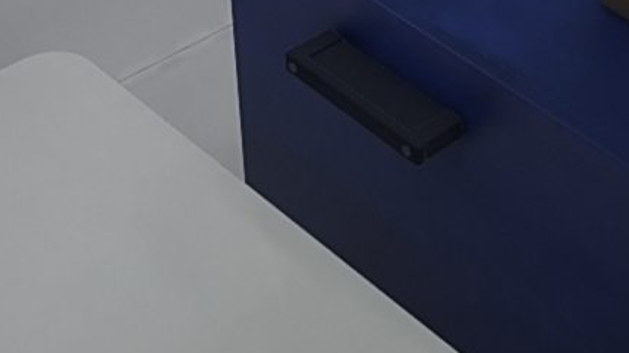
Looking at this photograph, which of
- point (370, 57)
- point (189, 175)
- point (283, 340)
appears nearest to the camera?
point (283, 340)

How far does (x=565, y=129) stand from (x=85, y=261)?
13.60 inches

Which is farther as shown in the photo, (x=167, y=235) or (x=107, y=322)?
(x=167, y=235)

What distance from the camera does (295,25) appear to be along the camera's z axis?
90.1cm

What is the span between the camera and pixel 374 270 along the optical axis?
98.7 centimetres

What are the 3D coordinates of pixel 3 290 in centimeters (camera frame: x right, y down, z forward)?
(-21.1, 7.8, 82.1)

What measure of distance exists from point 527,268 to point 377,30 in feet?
0.632

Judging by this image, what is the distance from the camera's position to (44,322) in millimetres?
800

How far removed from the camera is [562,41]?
2.529 ft

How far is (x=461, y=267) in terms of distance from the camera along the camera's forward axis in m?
0.880

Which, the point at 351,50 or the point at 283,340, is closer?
the point at 283,340

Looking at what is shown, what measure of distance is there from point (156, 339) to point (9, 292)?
11.2cm

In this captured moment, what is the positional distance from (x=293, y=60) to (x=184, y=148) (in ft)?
0.445

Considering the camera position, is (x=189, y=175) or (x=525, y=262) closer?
(x=525, y=262)

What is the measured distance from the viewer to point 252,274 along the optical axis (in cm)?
82.8

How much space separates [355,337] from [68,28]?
154.5cm

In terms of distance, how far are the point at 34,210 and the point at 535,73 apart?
37.8cm

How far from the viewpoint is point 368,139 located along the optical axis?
0.897 meters

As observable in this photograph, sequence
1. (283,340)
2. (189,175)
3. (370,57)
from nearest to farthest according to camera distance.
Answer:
(283,340), (370,57), (189,175)

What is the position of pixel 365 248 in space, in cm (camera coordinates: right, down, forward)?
(4.2, 5.9, 98.1)

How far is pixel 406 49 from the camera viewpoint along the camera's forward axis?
0.803 meters

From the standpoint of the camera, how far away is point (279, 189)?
3.460ft

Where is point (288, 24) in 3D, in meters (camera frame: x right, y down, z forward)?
(-0.020, -0.116, 0.909)
